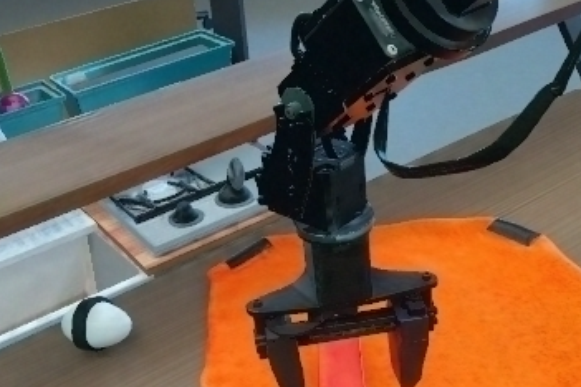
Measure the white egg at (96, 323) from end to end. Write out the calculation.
Physical size ≈ 4.0 cm
Endpoints: (75, 345), (114, 306)
Apparent size = √((114 - 75)² + (345 - 306)²) = 55 px
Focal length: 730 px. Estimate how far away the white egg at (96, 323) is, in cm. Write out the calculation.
Depth = focal length × physical size / apparent size = 730 × 4.0 / 55 = 53.1 cm
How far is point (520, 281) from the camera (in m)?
0.56
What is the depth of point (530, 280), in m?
0.56
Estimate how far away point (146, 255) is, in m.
0.94
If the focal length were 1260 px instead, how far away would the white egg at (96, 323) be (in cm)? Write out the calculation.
Depth = focal length × physical size / apparent size = 1260 × 4.0 / 55 = 91.6 cm
